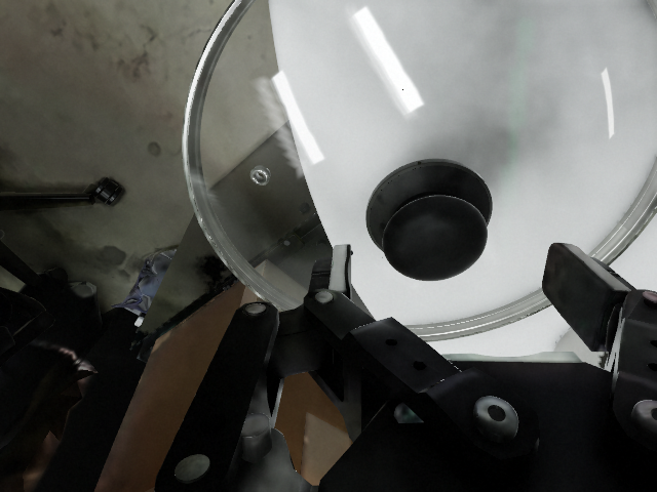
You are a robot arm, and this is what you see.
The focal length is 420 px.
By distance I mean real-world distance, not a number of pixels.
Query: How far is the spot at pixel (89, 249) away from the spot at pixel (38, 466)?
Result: 0.55 m
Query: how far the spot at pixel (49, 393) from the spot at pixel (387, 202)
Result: 1.30 m
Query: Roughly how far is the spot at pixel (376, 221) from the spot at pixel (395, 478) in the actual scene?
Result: 0.14 m
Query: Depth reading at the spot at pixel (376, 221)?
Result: 0.20 m
